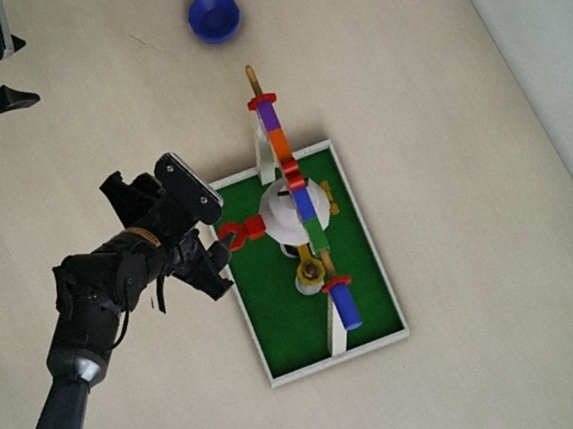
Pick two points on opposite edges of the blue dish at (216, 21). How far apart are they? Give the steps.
Physical size ≈ 5.9 cm
Edge pixels: (188, 18), (240, 18)
Size in the image = 240 − 188 = 52 px
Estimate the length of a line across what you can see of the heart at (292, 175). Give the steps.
Physical size ≈ 3.4 cm
Edge pixels: (292, 157), (292, 190)
Size in the image = 190 − 157 = 33 px
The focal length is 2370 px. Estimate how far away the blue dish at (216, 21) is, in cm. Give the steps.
Distance from the camera = focal length × physical size ÷ size in the image = 2370 × 5.9 ÷ 52 = 268.9 cm
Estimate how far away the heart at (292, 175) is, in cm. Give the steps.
Distance from the camera = focal length × physical size ÷ size in the image = 2370 × 3.4 ÷ 33 = 244.2 cm
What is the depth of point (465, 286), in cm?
261.7
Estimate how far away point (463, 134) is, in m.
2.67
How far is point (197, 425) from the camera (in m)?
2.58
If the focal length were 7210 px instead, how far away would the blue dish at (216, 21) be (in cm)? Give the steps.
Distance from the camera = focal length × physical size ÷ size in the image = 7210 × 5.9 ÷ 52 = 818.1 cm
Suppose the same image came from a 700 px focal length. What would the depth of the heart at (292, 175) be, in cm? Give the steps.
Distance from the camera = focal length × physical size ÷ size in the image = 700 × 3.4 ÷ 33 = 72.1 cm
